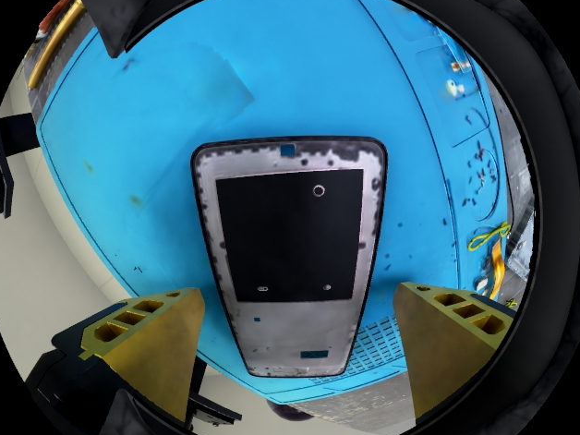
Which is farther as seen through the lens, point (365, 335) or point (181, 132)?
point (365, 335)

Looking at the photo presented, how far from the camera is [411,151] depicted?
0.254 ft

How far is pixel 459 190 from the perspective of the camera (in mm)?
81

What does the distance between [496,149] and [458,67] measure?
4.5 centimetres

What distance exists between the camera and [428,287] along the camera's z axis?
3.01 inches

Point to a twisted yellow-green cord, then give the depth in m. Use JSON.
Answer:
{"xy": [489, 234], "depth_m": 0.087}

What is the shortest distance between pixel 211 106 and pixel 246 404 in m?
2.037

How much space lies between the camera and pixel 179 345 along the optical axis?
0.228ft

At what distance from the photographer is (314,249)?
88mm

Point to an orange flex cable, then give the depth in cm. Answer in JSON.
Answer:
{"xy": [497, 270], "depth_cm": 9.4}

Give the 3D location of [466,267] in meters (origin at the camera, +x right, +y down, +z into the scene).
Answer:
(0.108, 0.031, 0.100)

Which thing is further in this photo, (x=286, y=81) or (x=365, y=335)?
(x=365, y=335)

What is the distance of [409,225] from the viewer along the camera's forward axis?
9.1 centimetres

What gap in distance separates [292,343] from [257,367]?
0.044 m

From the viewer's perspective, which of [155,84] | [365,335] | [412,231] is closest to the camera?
[155,84]

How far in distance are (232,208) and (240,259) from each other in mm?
24

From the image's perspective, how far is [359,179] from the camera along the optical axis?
0.250 ft

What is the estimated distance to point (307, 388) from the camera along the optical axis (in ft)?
0.512

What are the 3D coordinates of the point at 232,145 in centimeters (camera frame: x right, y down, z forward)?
(-2.0, -2.5, 7.2)
